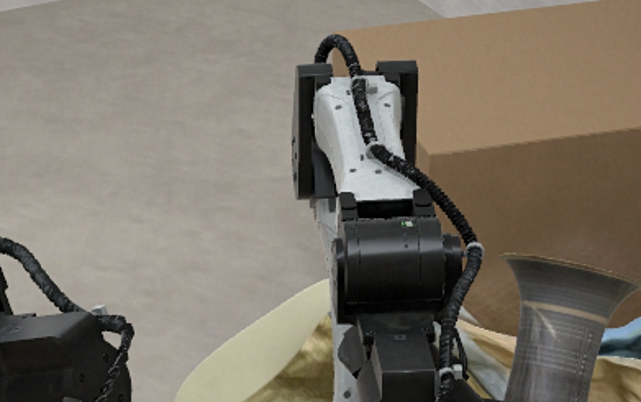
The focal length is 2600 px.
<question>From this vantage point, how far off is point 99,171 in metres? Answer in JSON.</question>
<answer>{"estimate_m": 3.08}</answer>
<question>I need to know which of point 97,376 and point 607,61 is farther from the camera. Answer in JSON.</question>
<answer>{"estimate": "point 607,61"}</answer>
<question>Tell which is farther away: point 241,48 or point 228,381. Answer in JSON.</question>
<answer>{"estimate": "point 241,48"}</answer>
